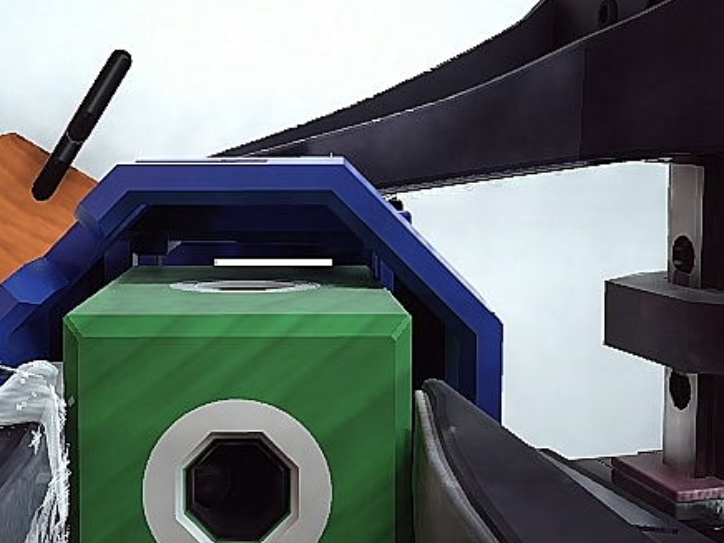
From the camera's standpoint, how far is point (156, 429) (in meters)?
0.103

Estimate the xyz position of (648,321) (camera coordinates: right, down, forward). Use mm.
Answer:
(42, 7, 195)

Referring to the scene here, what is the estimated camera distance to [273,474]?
4.70 inches

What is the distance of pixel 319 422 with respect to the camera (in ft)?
0.339

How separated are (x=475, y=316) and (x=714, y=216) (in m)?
0.081

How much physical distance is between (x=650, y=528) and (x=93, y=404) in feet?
0.335

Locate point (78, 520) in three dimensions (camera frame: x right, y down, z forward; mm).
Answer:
(-22, 20, 103)

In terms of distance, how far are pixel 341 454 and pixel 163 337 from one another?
17 mm

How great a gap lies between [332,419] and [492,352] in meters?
0.027

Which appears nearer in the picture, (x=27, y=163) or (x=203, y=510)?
(x=203, y=510)

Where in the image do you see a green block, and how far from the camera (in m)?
(296, 387), 0.103 m

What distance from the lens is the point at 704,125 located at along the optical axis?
0.165m

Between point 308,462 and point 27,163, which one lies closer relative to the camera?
point 308,462

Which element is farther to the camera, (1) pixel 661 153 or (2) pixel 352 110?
(2) pixel 352 110

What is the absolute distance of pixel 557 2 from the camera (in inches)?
8.48

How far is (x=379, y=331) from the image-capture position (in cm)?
10.3

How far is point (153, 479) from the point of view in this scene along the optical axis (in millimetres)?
103

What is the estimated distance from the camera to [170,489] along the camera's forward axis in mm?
103
